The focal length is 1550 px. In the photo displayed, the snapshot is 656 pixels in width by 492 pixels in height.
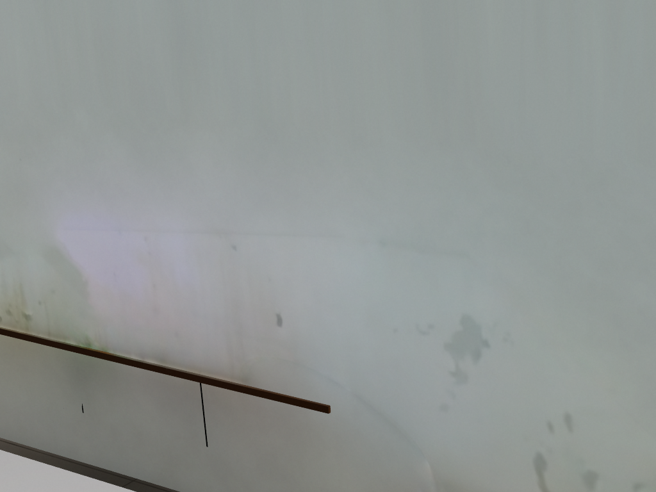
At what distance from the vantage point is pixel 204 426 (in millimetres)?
3489

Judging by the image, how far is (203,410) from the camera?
347.6 centimetres
